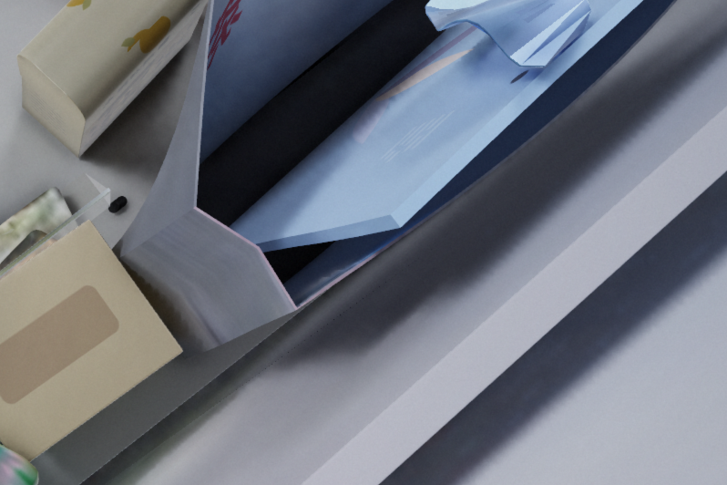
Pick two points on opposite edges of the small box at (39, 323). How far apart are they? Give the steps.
True size ≈ 7.7 cm
Endpoints: (5, 275), (101, 410)
Size in the image = sqrt((101 - 5)^2 + (410 - 275)^2) = 166 px
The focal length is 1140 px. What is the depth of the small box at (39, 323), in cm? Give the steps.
Depth = focal length * true size / size in the image = 1140 * 7.7 / 166 = 52.9 cm
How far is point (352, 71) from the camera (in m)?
0.678
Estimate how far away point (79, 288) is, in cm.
53.6
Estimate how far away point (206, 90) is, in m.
0.572
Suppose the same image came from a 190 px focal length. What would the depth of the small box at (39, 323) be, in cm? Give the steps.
Depth = focal length * true size / size in the image = 190 * 7.7 / 166 = 8.8 cm
